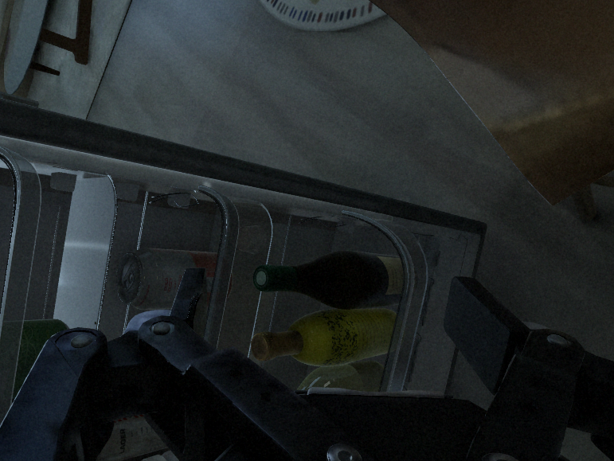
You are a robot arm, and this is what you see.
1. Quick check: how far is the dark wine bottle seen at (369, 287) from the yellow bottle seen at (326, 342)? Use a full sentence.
From the dark wine bottle seen at (369, 287) to the yellow bottle seen at (326, 342) it is 0.086 m.
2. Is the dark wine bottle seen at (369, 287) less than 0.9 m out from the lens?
yes
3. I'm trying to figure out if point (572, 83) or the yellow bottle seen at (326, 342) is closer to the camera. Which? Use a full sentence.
Comparing how far point (572, 83) and the yellow bottle seen at (326, 342) are from the camera, the nearer is the yellow bottle seen at (326, 342).
